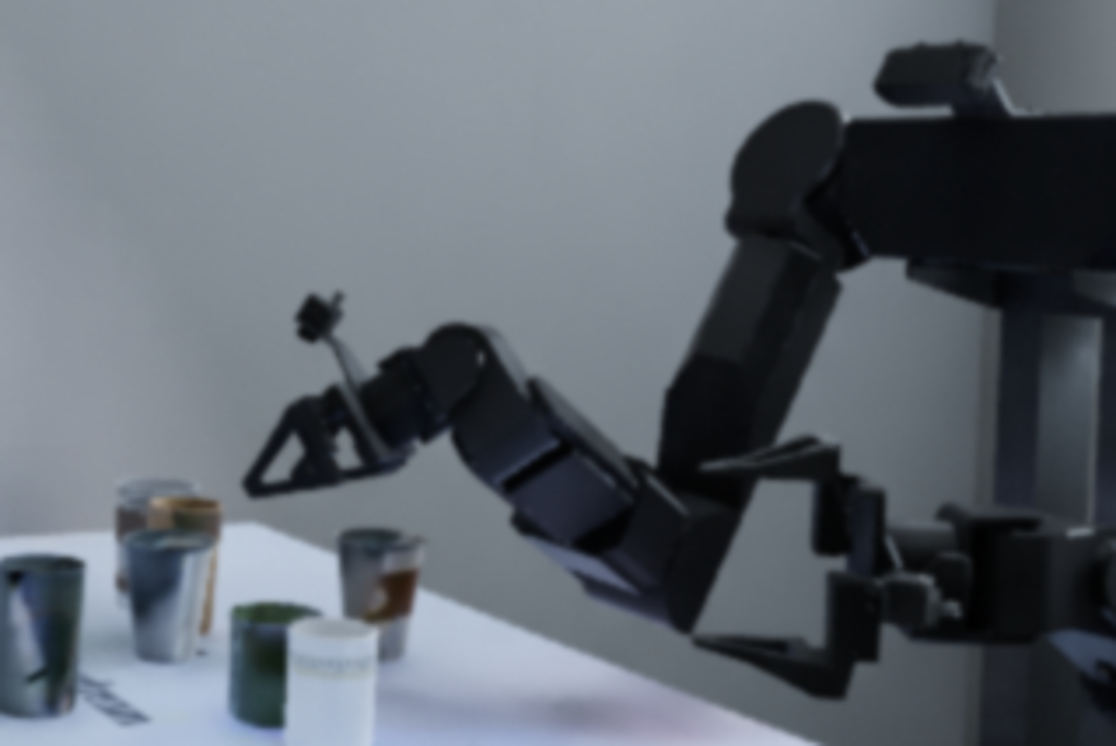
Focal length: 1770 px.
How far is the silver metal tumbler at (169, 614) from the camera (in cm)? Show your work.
True size ~ 12.3 cm
Opposite edges: (169, 528), (169, 665)
Apparent size = 665 - 528 = 137 px
Distance from the camera = focal length * true size / apparent size = 1770 * 12.3 / 137 = 158.9 cm
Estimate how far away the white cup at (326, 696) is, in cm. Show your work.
True size ~ 6.0 cm
Opposite edges: (287, 696), (373, 696)
Apparent size = 373 - 287 = 86 px
Distance from the camera = focal length * true size / apparent size = 1770 * 6.0 / 86 = 123.5 cm
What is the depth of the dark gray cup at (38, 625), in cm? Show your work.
True size ~ 12.8 cm
Opposite edges: (33, 717), (42, 554)
Apparent size = sqrt((42 - 33)**2 + (717 - 554)**2) = 163 px
Distance from the camera = focal length * true size / apparent size = 1770 * 12.8 / 163 = 139.0 cm
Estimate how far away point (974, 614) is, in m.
1.032
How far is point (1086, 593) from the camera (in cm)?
104.5
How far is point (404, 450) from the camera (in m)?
1.340
